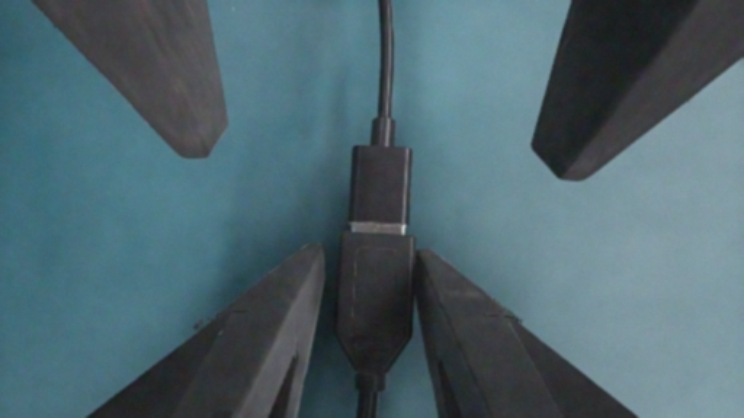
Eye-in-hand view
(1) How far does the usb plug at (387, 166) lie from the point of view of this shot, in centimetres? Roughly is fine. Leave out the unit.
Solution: 10
